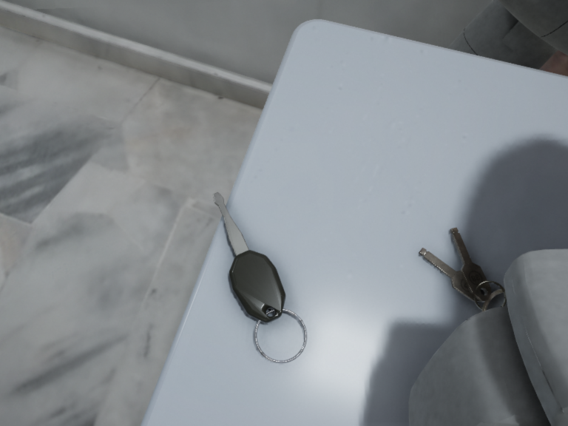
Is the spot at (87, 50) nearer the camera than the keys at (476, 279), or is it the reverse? the keys at (476, 279)
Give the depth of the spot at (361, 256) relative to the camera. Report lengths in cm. 29.8 centimetres
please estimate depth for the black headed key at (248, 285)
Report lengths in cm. 27.6 centimetres
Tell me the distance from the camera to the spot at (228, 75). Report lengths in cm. 115.3 centimetres
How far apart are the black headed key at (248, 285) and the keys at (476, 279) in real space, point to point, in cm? 14.0 centimetres
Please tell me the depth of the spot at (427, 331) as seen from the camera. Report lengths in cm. 28.2 centimetres
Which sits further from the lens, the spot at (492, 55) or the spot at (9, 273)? the spot at (9, 273)
